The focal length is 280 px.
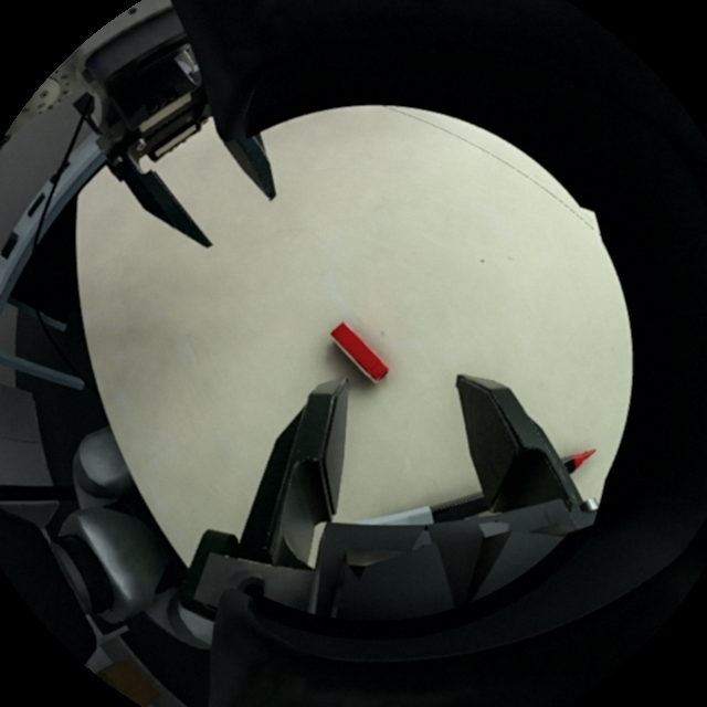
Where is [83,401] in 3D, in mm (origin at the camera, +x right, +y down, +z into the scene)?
(-1534, 273, 1076)

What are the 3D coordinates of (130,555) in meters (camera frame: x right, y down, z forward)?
(-0.241, 0.219, 0.183)

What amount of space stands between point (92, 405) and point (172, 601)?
1.494m

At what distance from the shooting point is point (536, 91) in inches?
0.39

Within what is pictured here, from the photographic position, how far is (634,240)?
9 millimetres

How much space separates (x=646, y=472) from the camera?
0.34 inches

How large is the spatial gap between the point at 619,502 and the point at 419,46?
0.099 ft

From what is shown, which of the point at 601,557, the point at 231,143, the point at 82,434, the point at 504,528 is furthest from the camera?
the point at 82,434

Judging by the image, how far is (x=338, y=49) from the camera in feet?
0.036

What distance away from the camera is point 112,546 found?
0.561ft

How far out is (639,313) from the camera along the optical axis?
0.010m

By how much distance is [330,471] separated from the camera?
66mm

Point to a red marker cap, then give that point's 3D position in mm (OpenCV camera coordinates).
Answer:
(372, 367), at (10, 7, 141)

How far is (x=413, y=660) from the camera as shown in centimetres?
1.0

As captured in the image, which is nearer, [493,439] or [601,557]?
[601,557]

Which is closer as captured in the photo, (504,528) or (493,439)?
(504,528)

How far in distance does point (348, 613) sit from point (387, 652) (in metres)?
0.012
